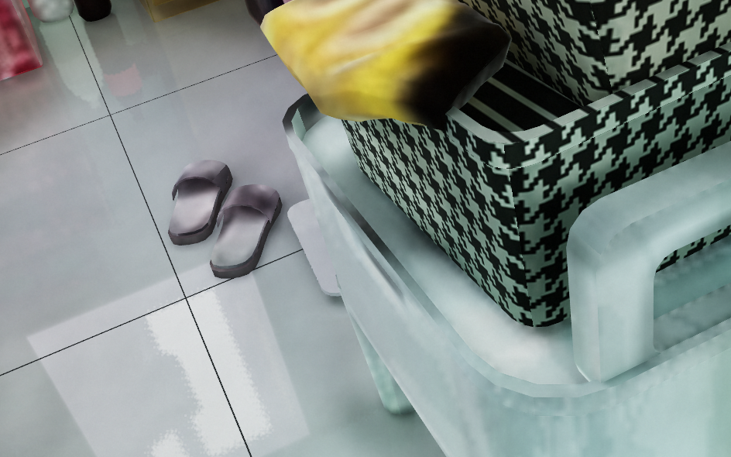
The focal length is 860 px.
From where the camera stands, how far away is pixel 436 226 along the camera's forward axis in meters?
0.700

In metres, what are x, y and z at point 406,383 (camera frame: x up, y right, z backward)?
(-0.154, 0.041, -0.859)

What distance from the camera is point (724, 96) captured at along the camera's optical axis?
0.570m

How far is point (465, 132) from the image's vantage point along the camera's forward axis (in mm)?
537

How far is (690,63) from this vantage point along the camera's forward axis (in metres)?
0.542

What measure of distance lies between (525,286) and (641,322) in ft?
0.297

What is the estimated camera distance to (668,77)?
1.754ft

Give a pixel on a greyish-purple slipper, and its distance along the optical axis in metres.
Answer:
(262,207), 1.536 metres

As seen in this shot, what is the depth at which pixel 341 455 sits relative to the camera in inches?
44.03

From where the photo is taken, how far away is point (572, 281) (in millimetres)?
526

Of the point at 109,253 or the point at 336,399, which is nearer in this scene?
the point at 336,399

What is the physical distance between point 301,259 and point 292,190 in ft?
0.717

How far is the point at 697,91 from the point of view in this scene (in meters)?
0.555

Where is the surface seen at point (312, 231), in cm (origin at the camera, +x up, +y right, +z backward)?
(-0.6, -9.1, -148.1)

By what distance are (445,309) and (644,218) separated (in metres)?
0.221

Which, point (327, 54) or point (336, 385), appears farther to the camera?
point (336, 385)

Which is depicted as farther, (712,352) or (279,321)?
(279,321)

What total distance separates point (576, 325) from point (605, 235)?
8.3 centimetres
